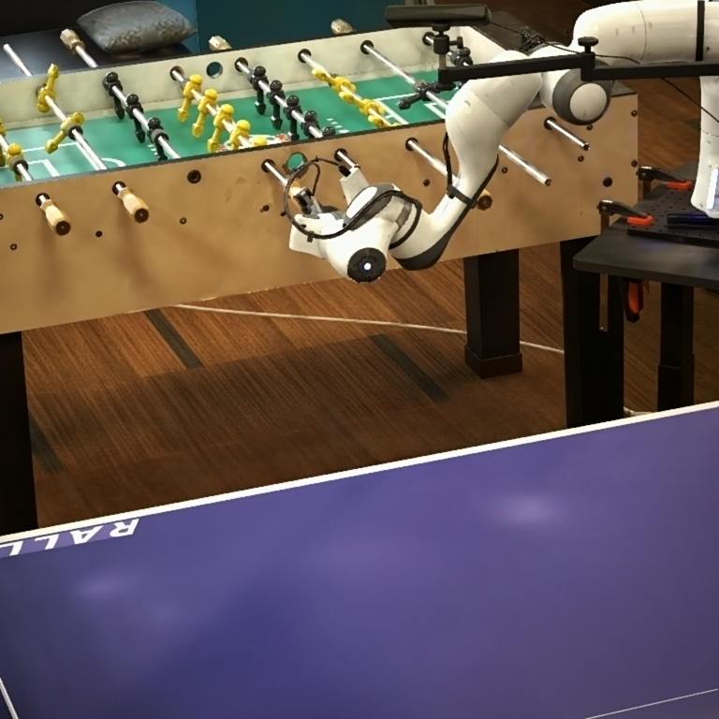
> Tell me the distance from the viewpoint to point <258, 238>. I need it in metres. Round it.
It's roughly 4.7 m from the lens.
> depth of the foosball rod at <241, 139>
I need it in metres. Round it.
I'd say 4.8 m.
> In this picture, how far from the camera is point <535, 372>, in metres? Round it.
That's 5.8 m.
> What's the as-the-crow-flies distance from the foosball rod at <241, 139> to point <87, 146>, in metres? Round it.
The distance is about 0.3 m.
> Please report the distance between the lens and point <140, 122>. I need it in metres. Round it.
Close to 5.0 m.
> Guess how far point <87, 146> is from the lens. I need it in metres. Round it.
Close to 4.8 m.
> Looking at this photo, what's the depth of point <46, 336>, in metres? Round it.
About 6.1 m from the camera.
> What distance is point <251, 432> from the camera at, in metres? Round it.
Approximately 5.5 m.
